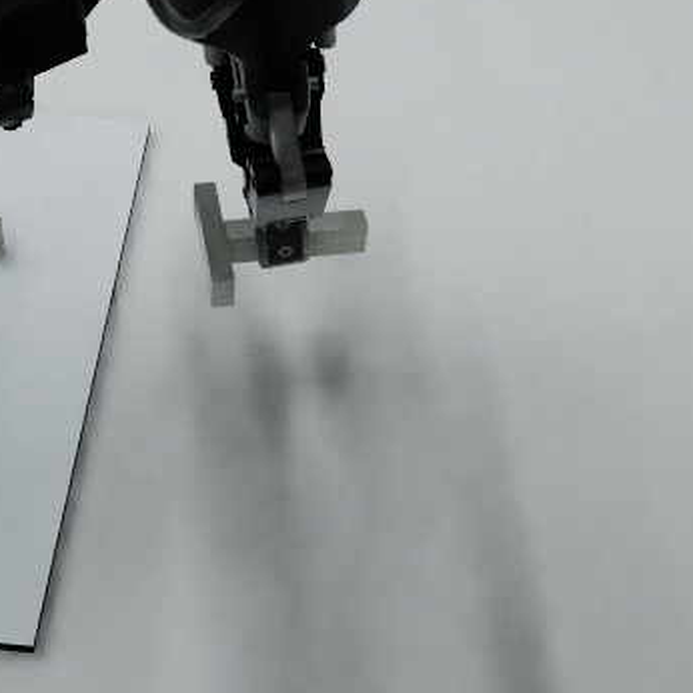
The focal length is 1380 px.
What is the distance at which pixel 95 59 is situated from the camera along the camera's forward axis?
0.74 m

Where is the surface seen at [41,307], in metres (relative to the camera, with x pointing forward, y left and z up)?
(0.603, 0.134, 0.017)

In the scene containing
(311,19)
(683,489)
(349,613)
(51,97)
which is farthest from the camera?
(51,97)

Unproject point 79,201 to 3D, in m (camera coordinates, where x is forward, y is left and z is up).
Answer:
(0.651, 0.128, 0.069)

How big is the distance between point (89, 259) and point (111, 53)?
168mm

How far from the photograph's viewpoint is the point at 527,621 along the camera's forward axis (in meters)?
0.53

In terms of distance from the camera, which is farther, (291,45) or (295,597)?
(295,597)

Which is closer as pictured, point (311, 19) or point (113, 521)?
point (311, 19)

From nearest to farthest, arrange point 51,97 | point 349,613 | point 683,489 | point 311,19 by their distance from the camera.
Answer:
point 311,19
point 349,613
point 683,489
point 51,97

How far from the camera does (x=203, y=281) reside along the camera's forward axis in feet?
2.07

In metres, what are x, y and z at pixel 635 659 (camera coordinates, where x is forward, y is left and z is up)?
(0.520, -0.107, -0.116)

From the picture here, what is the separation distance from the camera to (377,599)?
20.72 inches

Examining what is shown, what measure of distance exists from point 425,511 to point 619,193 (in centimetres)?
23.2

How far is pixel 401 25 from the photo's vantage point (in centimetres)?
78.6

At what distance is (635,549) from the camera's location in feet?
1.82

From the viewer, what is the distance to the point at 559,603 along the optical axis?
20.99 inches

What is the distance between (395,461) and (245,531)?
72mm

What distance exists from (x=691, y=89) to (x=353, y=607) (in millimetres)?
395

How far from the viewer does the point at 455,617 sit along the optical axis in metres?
0.52

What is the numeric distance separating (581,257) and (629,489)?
13.8cm

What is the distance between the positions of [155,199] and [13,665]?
0.838 ft

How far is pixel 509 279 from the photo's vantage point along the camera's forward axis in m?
0.65
